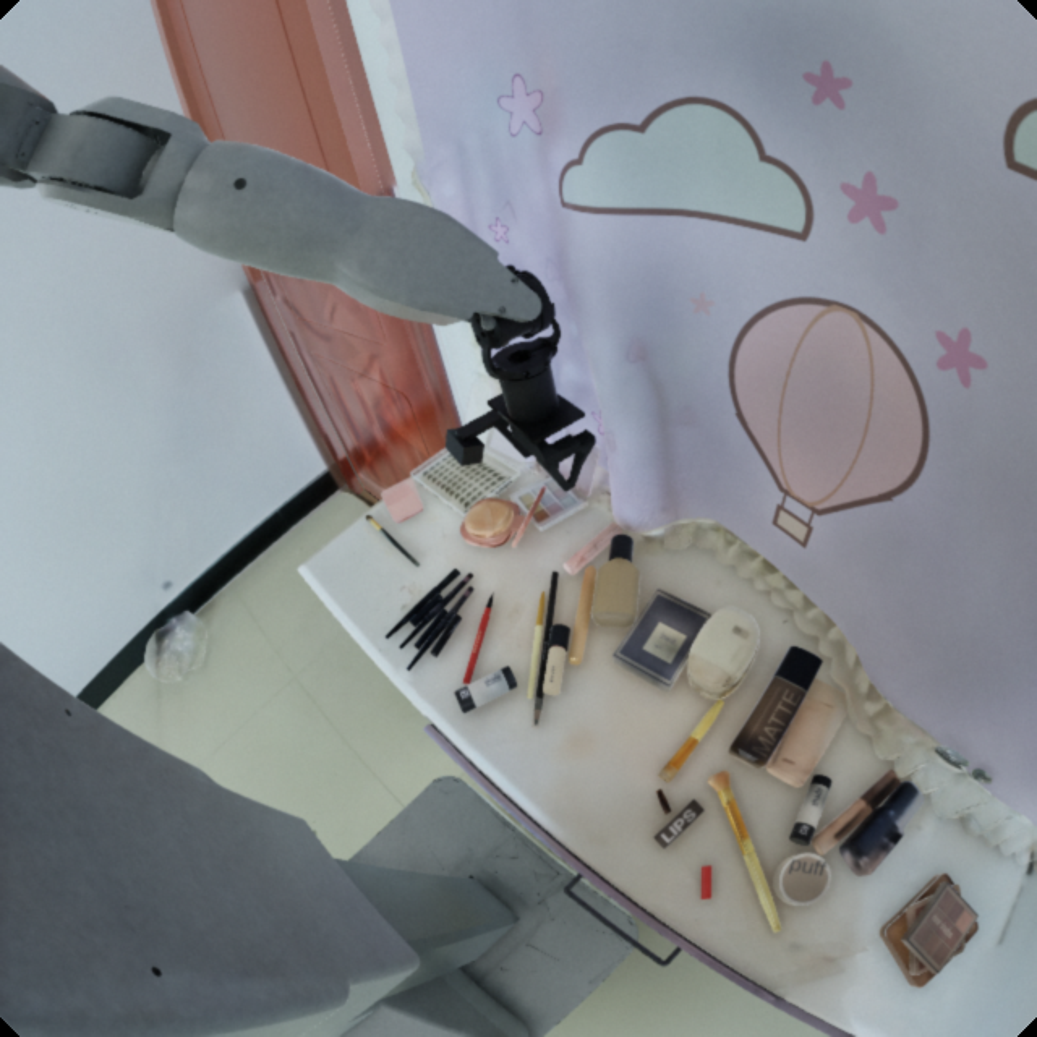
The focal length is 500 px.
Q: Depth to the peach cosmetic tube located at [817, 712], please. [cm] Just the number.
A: 38.7
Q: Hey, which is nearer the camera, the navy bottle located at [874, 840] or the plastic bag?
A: navy bottle
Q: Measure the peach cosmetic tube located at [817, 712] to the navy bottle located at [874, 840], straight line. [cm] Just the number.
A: 14.0
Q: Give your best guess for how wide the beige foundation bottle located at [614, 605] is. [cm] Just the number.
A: 4.6
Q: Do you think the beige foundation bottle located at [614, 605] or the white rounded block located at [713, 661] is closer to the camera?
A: white rounded block
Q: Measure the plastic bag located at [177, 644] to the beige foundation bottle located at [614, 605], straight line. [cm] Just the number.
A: 158.8
